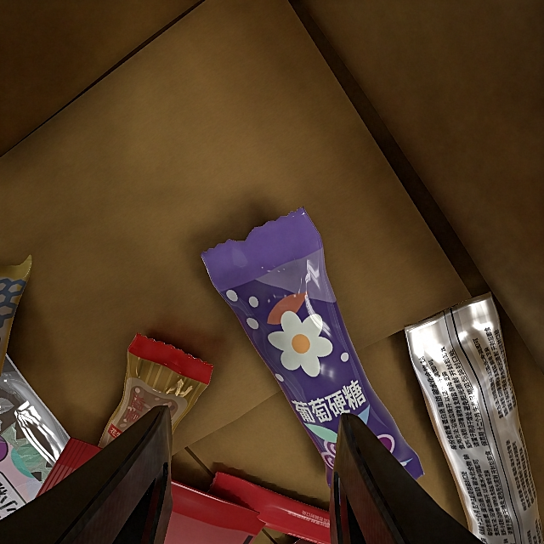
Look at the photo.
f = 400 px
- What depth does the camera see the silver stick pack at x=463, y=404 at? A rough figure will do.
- approximately 6 in
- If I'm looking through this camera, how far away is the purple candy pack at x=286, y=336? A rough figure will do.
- approximately 5 in
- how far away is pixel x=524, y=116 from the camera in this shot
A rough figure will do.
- approximately 3 in
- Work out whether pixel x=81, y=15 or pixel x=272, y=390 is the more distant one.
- pixel x=272, y=390
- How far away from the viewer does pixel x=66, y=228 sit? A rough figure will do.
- approximately 5 in
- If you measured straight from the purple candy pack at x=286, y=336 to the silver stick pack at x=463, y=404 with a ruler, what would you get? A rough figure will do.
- approximately 3 in
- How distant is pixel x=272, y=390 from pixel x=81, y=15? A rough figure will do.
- approximately 5 in
